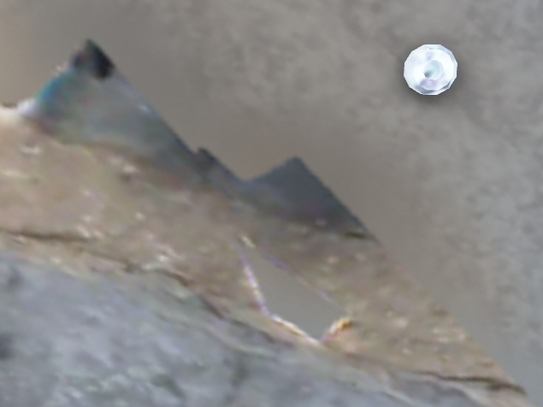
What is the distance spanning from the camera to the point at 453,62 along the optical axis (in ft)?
0.650

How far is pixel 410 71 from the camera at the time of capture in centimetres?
20.0

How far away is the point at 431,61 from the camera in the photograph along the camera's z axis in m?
0.203

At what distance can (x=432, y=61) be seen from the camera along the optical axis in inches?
7.98

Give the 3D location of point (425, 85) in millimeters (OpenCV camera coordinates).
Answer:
(48, -37, 200)

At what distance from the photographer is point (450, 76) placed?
0.199 meters

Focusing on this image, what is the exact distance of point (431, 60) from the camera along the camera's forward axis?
0.203 meters

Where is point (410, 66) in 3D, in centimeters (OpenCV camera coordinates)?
(4.4, -4.3, 20.0)

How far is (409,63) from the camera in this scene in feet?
0.655

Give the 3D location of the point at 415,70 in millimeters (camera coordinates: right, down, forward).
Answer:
(45, -42, 199)

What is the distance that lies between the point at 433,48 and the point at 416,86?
0.042ft

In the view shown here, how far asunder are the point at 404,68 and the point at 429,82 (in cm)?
1.0

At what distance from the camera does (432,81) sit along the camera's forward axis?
0.654 ft

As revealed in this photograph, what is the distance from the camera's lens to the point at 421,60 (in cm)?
19.8
